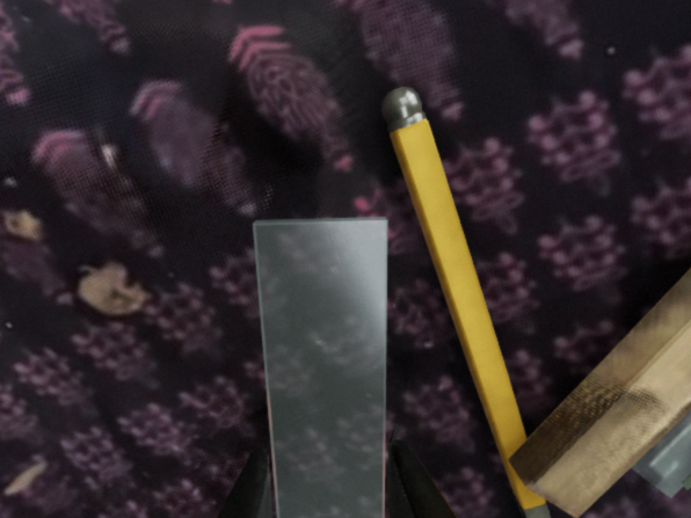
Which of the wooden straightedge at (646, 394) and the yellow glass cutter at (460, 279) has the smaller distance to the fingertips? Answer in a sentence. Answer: The yellow glass cutter is nearest.
